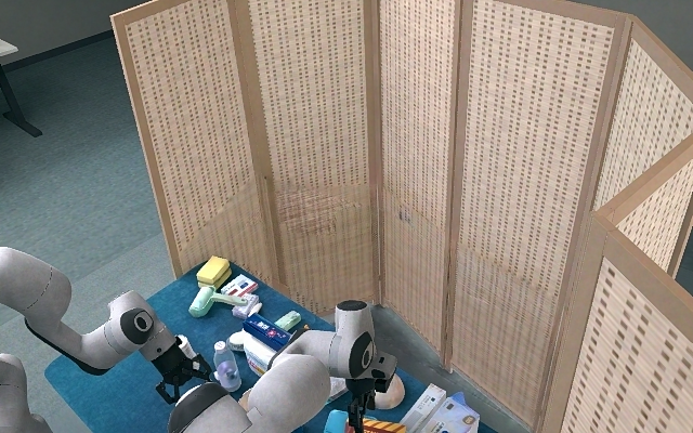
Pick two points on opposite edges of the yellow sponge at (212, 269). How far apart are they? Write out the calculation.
Physical size ≈ 10.7 cm
Edge pixels: (203, 281), (222, 258)
Size in pixels = sqrt((222 - 203)^2 + (281 - 258)^2) = 30 px
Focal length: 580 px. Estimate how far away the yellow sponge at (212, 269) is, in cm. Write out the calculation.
Distance = focal length * physical size / size in pixels = 580 * 10.7 / 30 = 206.9 cm
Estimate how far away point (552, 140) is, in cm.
163.0
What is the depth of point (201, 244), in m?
2.187
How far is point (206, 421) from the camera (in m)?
0.887
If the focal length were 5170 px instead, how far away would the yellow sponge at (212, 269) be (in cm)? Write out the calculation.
Distance = focal length * physical size / size in pixels = 5170 * 10.7 / 30 = 1844.0 cm
